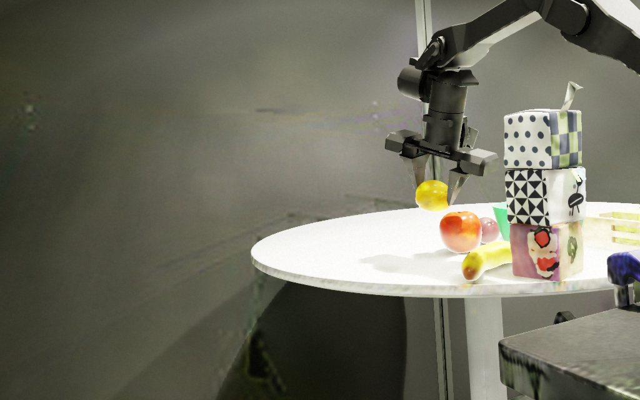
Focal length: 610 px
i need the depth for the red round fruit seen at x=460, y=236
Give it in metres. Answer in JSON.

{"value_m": 1.09}

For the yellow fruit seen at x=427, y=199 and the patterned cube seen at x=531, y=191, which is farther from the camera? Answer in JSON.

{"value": "yellow fruit"}

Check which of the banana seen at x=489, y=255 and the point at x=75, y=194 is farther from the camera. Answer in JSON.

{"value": "point at x=75, y=194"}

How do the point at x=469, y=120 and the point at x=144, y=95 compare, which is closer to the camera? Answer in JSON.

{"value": "point at x=144, y=95"}

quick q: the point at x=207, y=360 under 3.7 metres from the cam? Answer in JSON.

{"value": true}

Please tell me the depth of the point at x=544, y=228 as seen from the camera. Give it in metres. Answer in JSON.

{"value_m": 0.86}

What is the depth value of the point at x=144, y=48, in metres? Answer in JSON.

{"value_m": 1.56}

